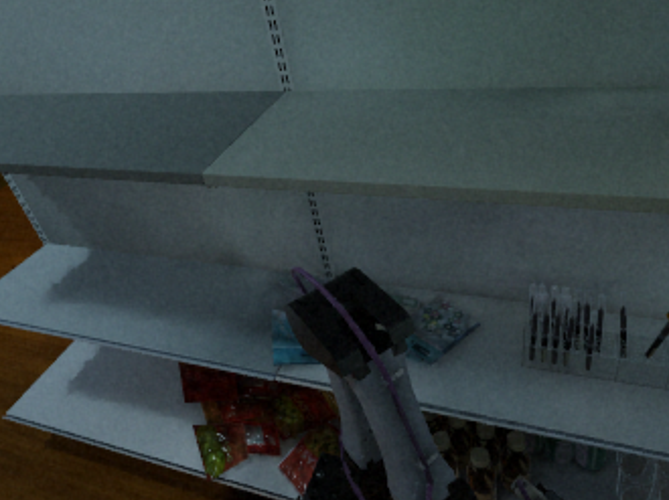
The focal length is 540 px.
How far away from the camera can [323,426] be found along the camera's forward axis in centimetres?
135.9

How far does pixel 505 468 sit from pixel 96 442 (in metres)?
1.020

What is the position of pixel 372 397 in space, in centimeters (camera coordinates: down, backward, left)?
(14.5, -55.3, -3.9)

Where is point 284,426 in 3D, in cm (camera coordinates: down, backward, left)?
(42.3, -136.8, 11.7)

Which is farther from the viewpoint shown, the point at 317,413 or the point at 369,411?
the point at 317,413

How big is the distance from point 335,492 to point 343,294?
40.4 centimetres

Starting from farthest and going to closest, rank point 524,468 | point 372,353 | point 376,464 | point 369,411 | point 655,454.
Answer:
1. point 524,468
2. point 655,454
3. point 376,464
4. point 369,411
5. point 372,353

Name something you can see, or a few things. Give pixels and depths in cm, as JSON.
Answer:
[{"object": "snack packet", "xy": [232, 448], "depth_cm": 134.7}]

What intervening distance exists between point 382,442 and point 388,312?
139 millimetres

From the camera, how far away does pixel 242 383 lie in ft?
4.847

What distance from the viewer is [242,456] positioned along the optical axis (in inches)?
52.58

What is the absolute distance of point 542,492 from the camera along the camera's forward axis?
674 millimetres

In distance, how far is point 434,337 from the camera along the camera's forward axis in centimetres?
107.3

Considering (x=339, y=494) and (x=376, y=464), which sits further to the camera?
(x=339, y=494)

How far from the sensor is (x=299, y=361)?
1.077 meters

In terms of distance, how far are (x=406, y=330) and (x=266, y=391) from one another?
960 mm

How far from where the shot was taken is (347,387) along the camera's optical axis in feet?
2.107

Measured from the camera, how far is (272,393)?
1.435 meters
